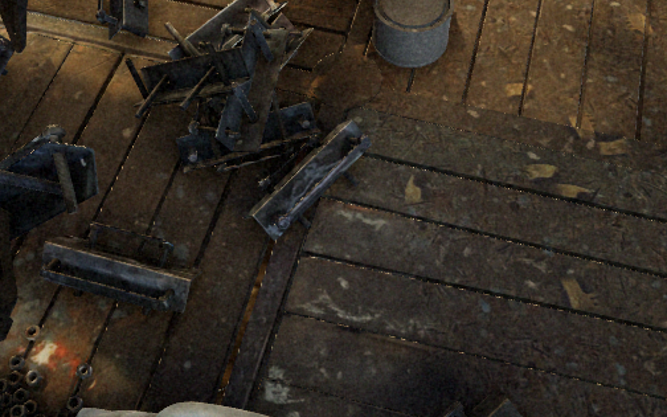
(1) Given the point at column 29, row 56 and the point at column 502, row 265, return the one closer to the camera.
Solution: the point at column 502, row 265
(2) For this image, determine the depth of the metal hardware at column 95, row 287.
Solution: roughly 67 cm
(3) In the actual world, the steel bracket at column 286, row 193 is how far from the grey bracket at column 72, row 184?
Solution: roughly 27 cm
(4) Distance of the grey bracket at column 72, row 184 from the lens?
Solution: roughly 48 cm
